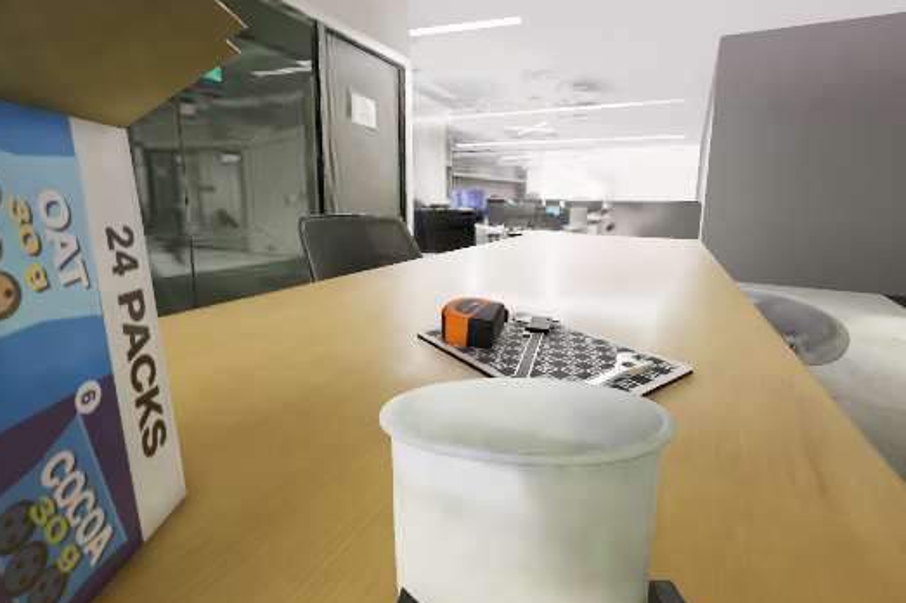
tool-frame planar end effector move to the tape measure ... Left by 3 cm; up by 6 cm
jaw tips to the tape measure forward along the tool axis ... 40 cm
